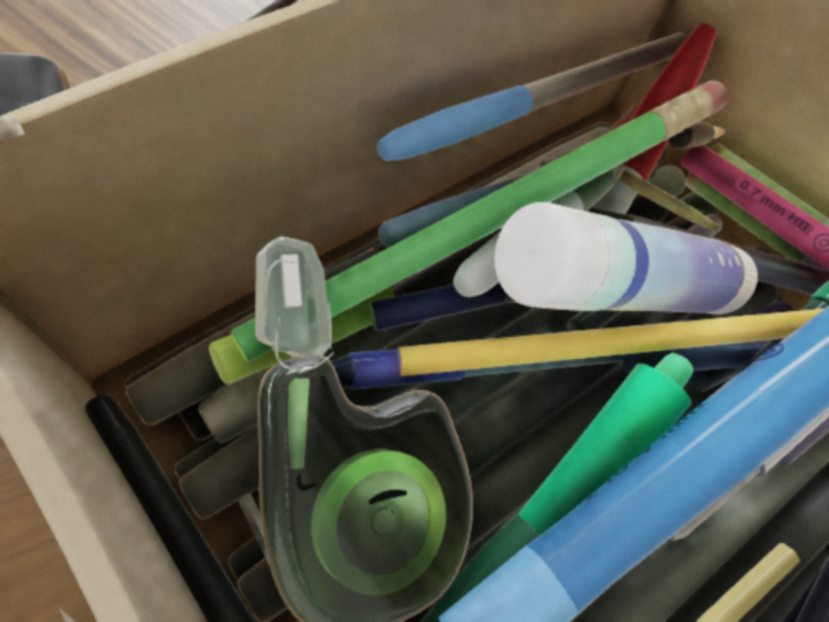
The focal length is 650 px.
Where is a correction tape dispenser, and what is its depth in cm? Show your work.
Location: (347, 477)
Endpoints: (259, 489), (471, 489)
Apparent size = 471 - 259 = 212 px
Actual size ≈ 4.7 cm
Distance = focal length · actual size / apparent size = 650 · 4.7 / 212 = 14.4 cm
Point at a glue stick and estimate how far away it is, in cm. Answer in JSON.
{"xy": [647, 281], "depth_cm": 14.6}
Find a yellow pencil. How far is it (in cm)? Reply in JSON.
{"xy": [468, 350], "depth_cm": 15.2}
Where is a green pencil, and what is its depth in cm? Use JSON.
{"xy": [689, 112], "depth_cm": 18.4}
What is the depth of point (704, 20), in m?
0.221
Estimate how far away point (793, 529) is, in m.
0.179
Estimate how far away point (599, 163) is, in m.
0.173
